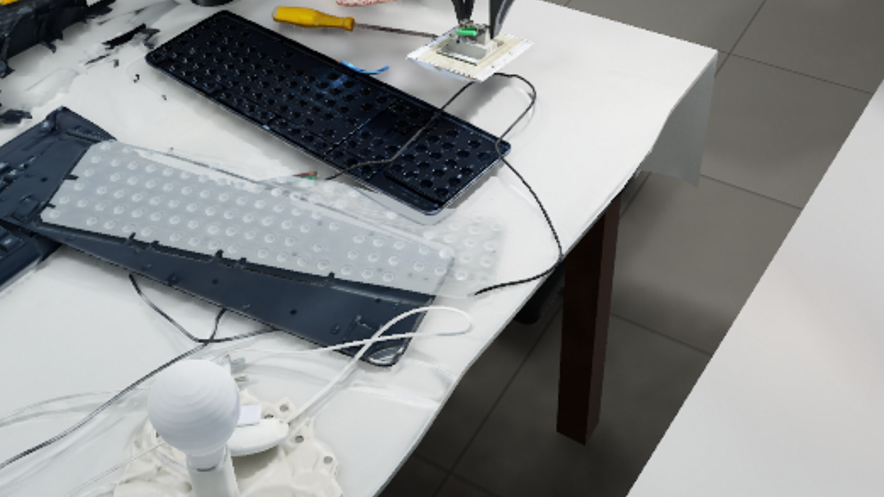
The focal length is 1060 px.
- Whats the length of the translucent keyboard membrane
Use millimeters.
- 421 millimeters
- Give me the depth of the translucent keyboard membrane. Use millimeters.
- 951 millimeters
